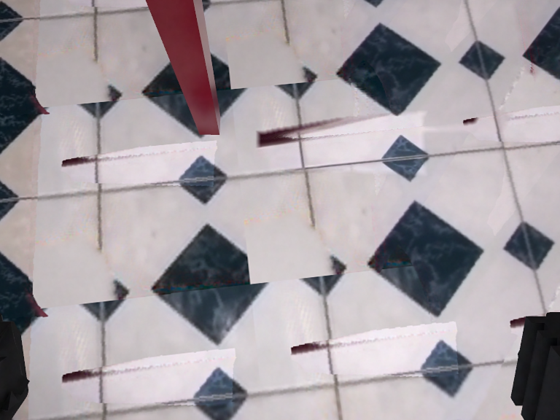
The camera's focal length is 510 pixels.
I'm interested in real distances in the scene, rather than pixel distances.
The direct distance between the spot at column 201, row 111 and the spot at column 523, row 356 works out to 657 mm.
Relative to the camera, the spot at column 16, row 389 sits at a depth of 83 mm.
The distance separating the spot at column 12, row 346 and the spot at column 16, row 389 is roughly 7 mm.
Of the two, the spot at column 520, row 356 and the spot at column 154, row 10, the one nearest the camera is the spot at column 520, row 356.
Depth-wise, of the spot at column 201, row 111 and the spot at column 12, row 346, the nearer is the spot at column 12, row 346.
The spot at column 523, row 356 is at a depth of 83 mm.
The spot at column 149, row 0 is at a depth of 490 mm.
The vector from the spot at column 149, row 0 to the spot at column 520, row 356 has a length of 491 mm.
